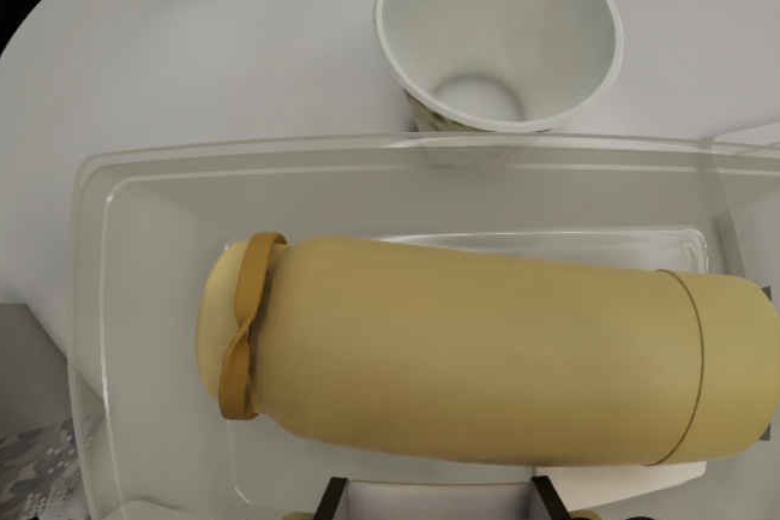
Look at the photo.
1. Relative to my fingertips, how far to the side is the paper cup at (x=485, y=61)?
Right by 27 millimeters
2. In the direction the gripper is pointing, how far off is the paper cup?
49 millimeters
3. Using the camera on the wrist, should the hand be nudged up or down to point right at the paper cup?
Up
